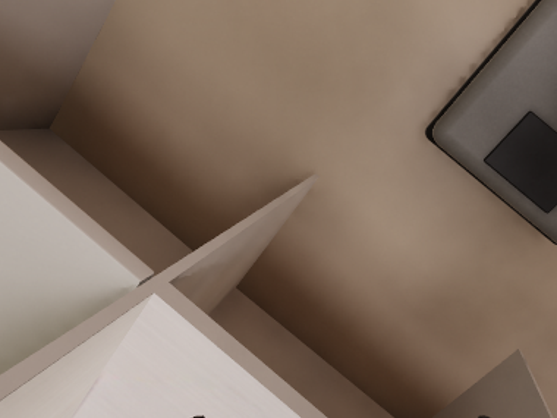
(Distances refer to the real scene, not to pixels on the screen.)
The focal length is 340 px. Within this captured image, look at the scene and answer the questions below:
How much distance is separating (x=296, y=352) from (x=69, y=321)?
34.68 inches

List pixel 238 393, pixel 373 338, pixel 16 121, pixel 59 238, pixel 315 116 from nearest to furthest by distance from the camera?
pixel 238 393, pixel 59 238, pixel 315 116, pixel 373 338, pixel 16 121

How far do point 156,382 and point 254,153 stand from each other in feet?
2.593

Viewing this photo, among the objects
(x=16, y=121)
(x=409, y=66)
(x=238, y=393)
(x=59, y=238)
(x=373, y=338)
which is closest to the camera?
(x=238, y=393)

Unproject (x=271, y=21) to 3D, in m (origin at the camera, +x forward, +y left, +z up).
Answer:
(1.016, 0.006, 0.559)

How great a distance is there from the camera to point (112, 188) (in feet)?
4.444

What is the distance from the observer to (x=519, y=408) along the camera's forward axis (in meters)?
0.859

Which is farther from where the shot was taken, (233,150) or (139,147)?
(139,147)

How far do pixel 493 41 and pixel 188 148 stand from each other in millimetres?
991

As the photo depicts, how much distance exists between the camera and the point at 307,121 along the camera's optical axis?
3.464 ft

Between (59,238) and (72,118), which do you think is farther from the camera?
(72,118)

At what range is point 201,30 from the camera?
3.625ft

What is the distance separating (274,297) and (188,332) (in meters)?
0.863

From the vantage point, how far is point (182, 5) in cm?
110.6

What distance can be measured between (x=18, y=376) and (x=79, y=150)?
4.046ft

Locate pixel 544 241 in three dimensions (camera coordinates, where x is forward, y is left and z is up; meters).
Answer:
(0.882, -0.789, -0.097)

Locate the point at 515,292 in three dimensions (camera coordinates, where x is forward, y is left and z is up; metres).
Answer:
(0.952, -0.738, -0.260)

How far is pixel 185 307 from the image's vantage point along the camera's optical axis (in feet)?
1.437

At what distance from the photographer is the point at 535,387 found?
85.0 cm

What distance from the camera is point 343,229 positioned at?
1.106 meters

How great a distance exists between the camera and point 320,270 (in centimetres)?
117.6

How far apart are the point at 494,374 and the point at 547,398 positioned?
19.8 centimetres
